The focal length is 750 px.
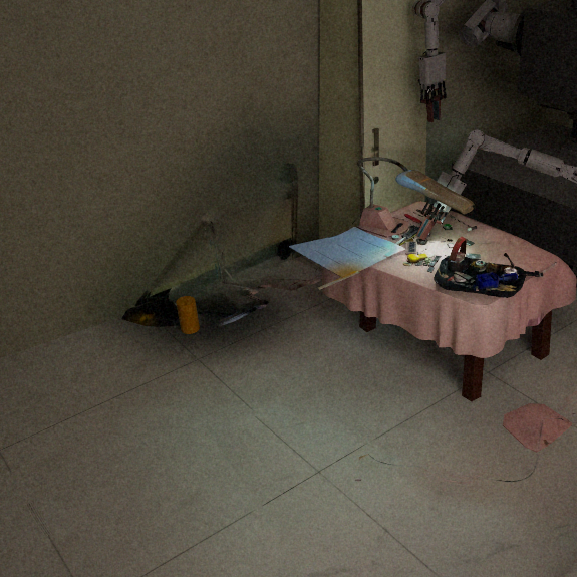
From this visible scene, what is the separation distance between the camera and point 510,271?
209.2 cm

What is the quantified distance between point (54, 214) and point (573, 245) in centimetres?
164.3

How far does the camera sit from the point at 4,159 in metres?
2.271

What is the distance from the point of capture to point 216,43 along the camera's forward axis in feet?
7.991

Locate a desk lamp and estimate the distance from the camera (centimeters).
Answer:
(384, 222), 236.7 centimeters

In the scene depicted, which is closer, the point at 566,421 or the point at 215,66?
the point at 566,421

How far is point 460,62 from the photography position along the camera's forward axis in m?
2.951

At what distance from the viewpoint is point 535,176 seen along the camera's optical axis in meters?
2.537

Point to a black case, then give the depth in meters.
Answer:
(443, 274), 2.126 meters

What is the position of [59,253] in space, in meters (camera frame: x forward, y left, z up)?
(2.483, 0.744, 0.114)

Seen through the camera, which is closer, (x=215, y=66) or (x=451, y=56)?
(x=215, y=66)

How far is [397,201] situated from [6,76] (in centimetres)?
130.4

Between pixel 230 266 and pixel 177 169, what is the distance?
1.477ft

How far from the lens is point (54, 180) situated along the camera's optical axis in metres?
2.371

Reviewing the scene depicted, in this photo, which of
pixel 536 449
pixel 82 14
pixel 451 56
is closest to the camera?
pixel 536 449

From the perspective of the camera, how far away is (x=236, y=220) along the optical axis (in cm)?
276.1

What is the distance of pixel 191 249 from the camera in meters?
2.720

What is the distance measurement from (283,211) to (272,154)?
23.4 centimetres

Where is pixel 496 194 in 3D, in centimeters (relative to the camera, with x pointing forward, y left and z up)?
(255.4, -70.5, 32.0)
